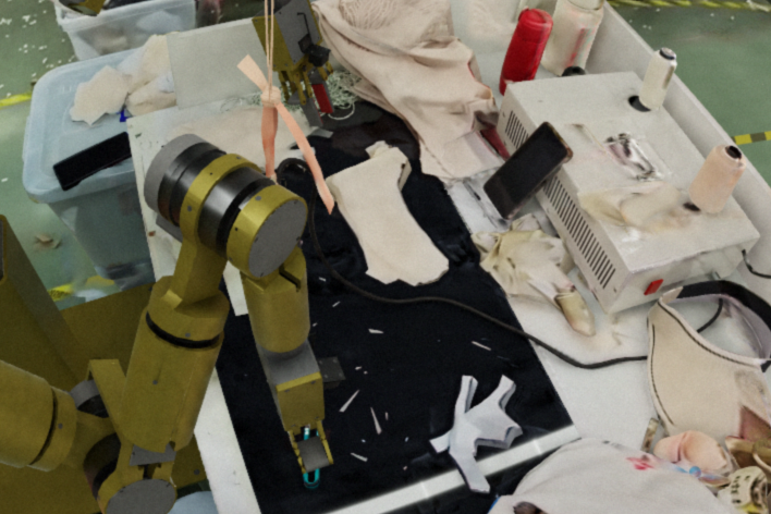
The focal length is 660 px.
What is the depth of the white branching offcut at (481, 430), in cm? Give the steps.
Physical size ≈ 7.9 cm
Edge pixels: (454, 416), (510, 445)
Apparent size = √((510 − 454)² + (445 − 416)²) = 63 px
Distance from the camera = focal length × physical size ÷ apparent size = 660 × 7.9 ÷ 63 = 82.8 cm
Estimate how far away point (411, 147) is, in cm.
105.9
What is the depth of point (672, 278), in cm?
92.2
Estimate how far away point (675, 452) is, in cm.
80.8
